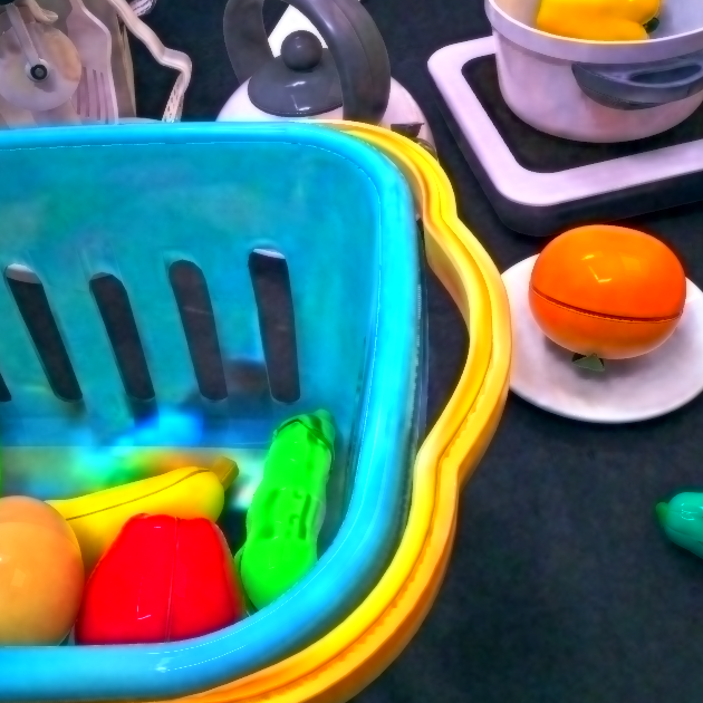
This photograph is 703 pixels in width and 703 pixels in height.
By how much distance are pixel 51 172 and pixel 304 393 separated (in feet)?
0.404

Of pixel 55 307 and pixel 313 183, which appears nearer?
pixel 313 183

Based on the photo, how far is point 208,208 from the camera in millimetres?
269

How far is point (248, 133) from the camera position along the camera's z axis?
251 mm

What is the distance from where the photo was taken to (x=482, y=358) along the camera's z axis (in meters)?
0.180

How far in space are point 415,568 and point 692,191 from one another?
29.2 cm

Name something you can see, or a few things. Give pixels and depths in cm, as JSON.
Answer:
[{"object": "hanging utensil", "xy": [54, 73], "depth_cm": 36.0}, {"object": "toy food", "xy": [8, 581], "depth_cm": 21.5}, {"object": "rounded peach-orange toy", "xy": [7, 511], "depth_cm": 23.7}, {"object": "green vegetable", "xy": [309, 451], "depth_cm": 27.8}, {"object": "purple eggplant", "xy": [700, 527], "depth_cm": 26.0}]

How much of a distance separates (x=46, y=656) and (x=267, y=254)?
10.39 inches

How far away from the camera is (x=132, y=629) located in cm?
22.3

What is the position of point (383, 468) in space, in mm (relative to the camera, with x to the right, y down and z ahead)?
(7, 24, 162)

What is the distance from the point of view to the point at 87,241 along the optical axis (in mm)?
284

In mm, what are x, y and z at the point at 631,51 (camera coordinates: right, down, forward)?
(117, -125, 331)

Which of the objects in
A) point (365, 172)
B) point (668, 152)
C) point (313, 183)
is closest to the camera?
point (365, 172)

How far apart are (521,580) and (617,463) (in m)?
0.063

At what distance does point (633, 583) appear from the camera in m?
0.272

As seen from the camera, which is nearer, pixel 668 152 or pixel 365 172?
pixel 365 172

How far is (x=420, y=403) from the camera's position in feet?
0.644

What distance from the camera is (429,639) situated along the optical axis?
0.266 meters
